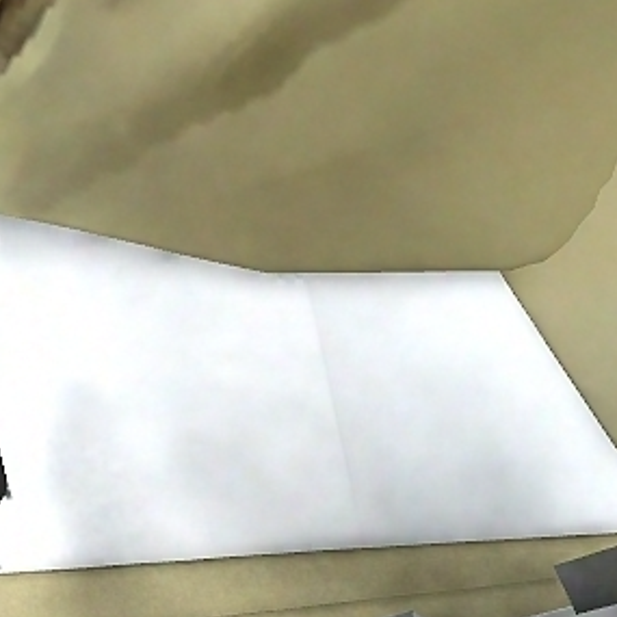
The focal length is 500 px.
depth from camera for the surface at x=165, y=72 0.159 m
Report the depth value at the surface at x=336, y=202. 0.178 m
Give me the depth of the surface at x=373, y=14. 0.169 m
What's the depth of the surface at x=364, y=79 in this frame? 0.172 m
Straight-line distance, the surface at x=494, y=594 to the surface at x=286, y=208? 0.148 m
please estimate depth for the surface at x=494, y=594 0.177 m
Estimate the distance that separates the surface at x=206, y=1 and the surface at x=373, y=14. 0.045 m
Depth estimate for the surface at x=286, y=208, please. 0.175 m
